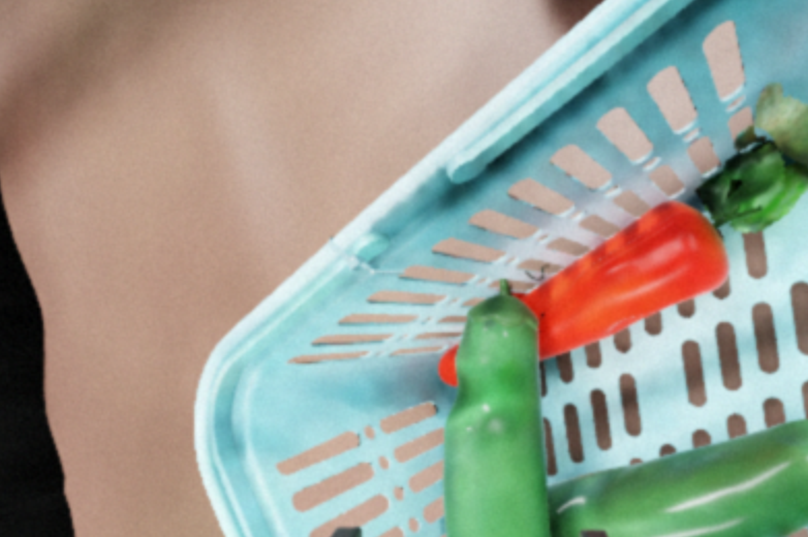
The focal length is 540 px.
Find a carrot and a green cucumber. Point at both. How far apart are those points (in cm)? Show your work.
Carrot: at (654, 250), depth ~ 22.9 cm
Green cucumber: at (478, 486), depth ~ 23.8 cm
Gap in the image plane ~ 12.6 cm
Depth gap = 23.8 - 22.9 = 0.9 cm
Total distance = sqrt(gap in the image plane**2 + depth gap**2) = sqrt(12.6**2 + 0.9**2) = 12.6 cm
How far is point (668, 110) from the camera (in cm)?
26.8
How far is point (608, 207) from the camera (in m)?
0.22
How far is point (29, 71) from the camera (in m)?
0.55
